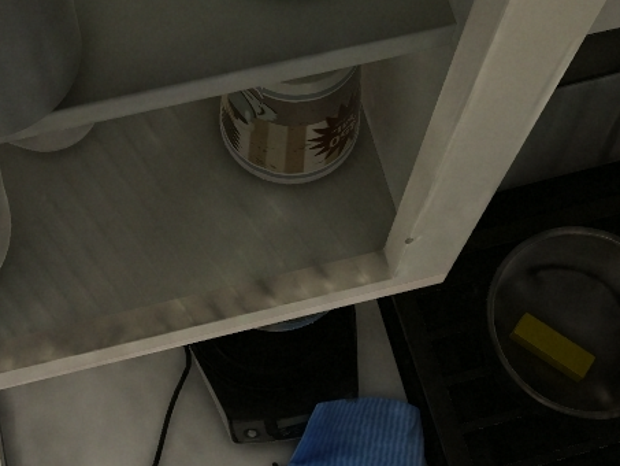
Less than 2500 mm from the camera: is that where the blue cloth at pixel (x=370, y=463) is? True or false? true
Work out how far the metal pot at pixel (x=570, y=269) is from the camera's viewpoint. Answer in millimetres. 1129
Out of the surface at (x=147, y=283) and the yellow block at pixel (x=575, y=355), which one is the farther away? yellow block at pixel (x=575, y=355)
How far apart, point to point, are the yellow block at pixel (x=575, y=355) and the blue cloth at pixel (x=370, y=463)? Answer in millimetres. 240
